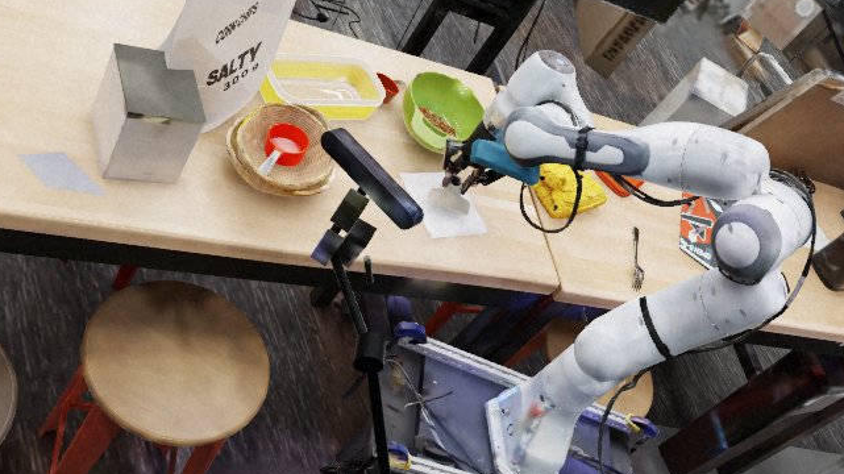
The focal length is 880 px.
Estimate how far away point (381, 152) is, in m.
1.740
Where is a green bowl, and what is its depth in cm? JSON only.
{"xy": [453, 103], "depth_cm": 189.3}
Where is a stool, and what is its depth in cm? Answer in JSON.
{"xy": [184, 340], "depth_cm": 163.3}
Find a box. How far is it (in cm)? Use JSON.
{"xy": [153, 134], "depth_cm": 130.1}
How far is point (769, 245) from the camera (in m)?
1.246
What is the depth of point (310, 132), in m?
1.589
